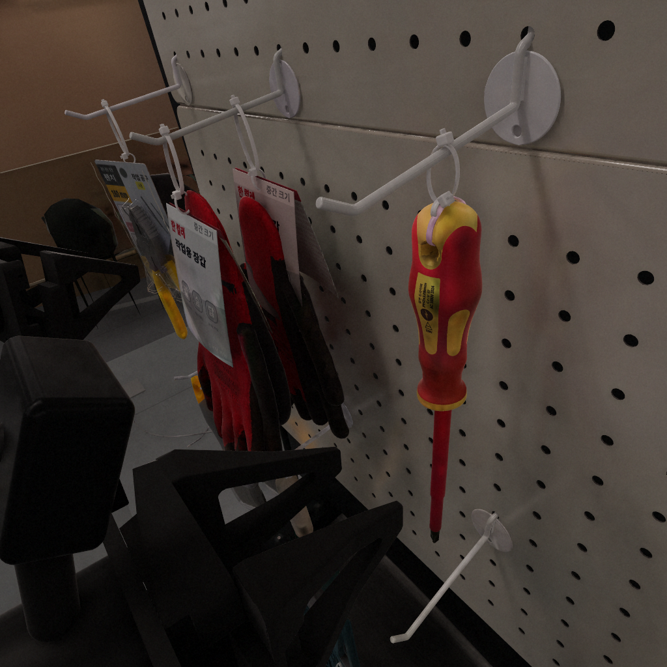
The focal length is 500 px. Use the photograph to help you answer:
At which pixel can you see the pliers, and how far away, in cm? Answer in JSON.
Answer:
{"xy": [154, 232], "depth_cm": 45.7}

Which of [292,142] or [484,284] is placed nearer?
[484,284]

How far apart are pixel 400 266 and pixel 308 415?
188 mm

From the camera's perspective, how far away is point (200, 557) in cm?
15.6

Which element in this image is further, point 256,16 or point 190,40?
point 190,40

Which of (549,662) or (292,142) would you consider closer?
(292,142)

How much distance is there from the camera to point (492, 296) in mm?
253

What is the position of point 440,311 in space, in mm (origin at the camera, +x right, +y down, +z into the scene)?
(44, -9, 204)

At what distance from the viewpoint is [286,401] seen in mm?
352

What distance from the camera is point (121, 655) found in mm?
143

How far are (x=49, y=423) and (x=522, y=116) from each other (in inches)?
7.62

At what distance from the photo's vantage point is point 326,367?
0.345 meters

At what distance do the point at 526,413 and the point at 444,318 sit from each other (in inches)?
3.95

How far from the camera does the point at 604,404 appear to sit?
0.227 metres

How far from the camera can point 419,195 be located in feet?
0.863

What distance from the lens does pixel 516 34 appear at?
18.5cm

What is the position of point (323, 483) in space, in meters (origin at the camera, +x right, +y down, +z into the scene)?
(-0.005, 0.070, 0.232)

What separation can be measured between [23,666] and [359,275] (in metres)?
0.267
